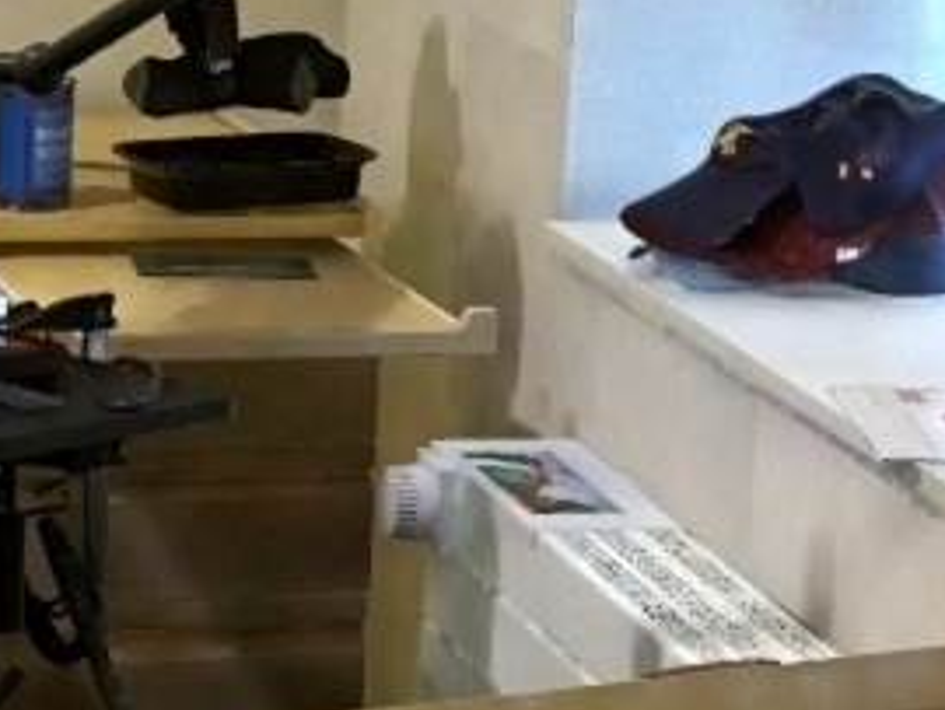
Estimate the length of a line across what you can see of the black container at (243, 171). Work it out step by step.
True size ≈ 21.0 cm
Opposite edges: (130, 178), (366, 164)
Size in the image = √((366 - 130)² + (178 - 164)²) = 236 px
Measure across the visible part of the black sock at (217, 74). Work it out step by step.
True size ≈ 20.3 cm
Opposite edges: (122, 77), (349, 71)
Size in the image = √((349 - 122)² + (77 - 71)²) = 227 px
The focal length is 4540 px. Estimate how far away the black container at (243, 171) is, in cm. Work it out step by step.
Distance from the camera = focal length × true size / size in the image = 4540 × 21.0 / 236 = 404.0 cm
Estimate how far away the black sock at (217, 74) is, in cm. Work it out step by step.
Distance from the camera = focal length × true size / size in the image = 4540 × 20.3 / 227 = 406.0 cm
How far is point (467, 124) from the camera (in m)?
4.100
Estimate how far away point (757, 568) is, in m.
3.330
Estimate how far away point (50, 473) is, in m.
3.953
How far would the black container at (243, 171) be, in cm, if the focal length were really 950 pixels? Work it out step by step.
Distance from the camera = focal length × true size / size in the image = 950 × 21.0 / 236 = 84.5 cm
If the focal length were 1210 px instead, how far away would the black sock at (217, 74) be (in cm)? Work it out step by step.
Distance from the camera = focal length × true size / size in the image = 1210 × 20.3 / 227 = 108.2 cm
